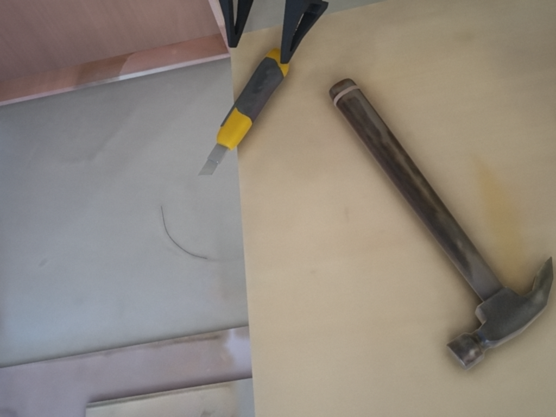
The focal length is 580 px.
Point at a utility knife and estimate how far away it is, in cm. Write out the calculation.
Position in the image: (247, 113)
Opposite edges: (231, 107), (254, 122)
Span in the image = √((254 - 231)² + (122 - 107)²) = 27 px
Real span ≈ 3.0 cm
Depth = focal length · real span / span in the image = 580 · 3.0 / 27 = 64.4 cm
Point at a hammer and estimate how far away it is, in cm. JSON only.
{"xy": [498, 303], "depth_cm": 50.1}
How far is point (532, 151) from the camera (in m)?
0.572
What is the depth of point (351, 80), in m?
0.630
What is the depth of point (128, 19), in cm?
174.0
